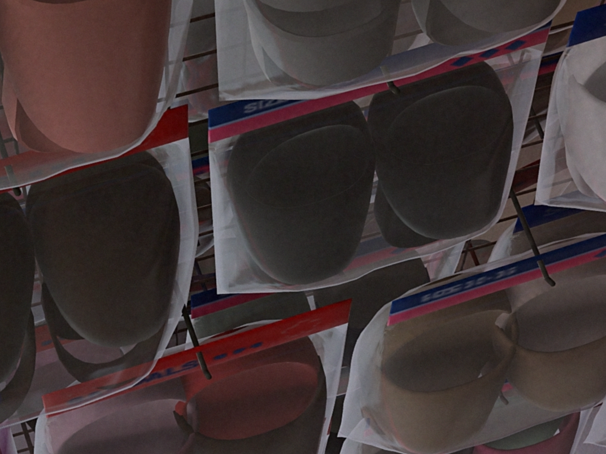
Estimate how far from the lens the sandal packet at <545, 356> is. I need it in feet. A rough figure will do. Answer: About 6 ft
Compute the norm of the vector from pixel <595, 17> to pixel <464, 294>. I need it in feet. A rough figure will do. Answer: About 1 ft
which is nearer, pixel <317, 322> or pixel <149, 145> Answer: Pixel <149, 145>
Find the distance between pixel <464, 294> and the camera. I need it in feet. A rough figure will do. Answer: About 5 ft
